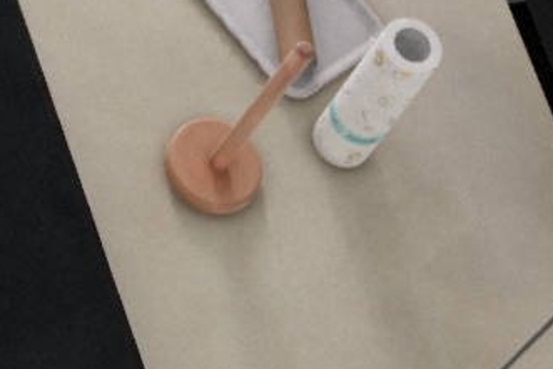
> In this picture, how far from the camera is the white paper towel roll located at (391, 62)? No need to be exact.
About 15 feet from the camera.
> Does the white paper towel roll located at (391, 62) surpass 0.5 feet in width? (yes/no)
No.
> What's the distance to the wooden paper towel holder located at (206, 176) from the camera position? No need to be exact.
Looks like 15 feet.
